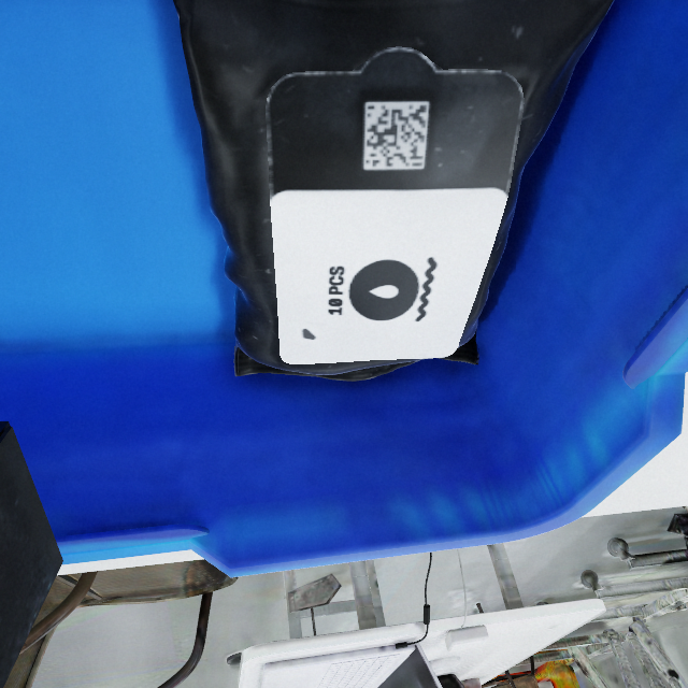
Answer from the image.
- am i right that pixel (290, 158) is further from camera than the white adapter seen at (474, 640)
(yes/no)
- no
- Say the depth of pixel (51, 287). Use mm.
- 187 millimetres
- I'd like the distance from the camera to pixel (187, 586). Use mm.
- 1420 millimetres
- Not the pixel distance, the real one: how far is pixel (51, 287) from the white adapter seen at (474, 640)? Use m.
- 0.920 metres
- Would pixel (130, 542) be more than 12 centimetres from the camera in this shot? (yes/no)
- yes
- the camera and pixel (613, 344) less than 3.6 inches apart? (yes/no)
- no
